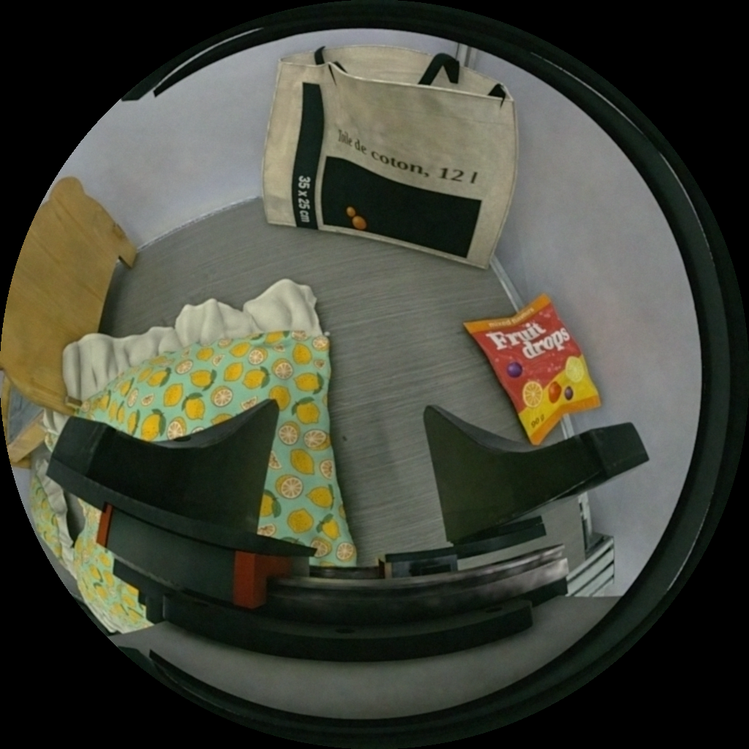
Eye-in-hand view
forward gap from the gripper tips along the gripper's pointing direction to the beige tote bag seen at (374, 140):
19.4 centimetres.
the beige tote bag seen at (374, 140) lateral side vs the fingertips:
Right.
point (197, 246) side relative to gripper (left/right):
Left.
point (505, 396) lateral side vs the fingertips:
Right.
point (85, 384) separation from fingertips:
36.5 centimetres.
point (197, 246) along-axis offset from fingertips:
31.3 centimetres.
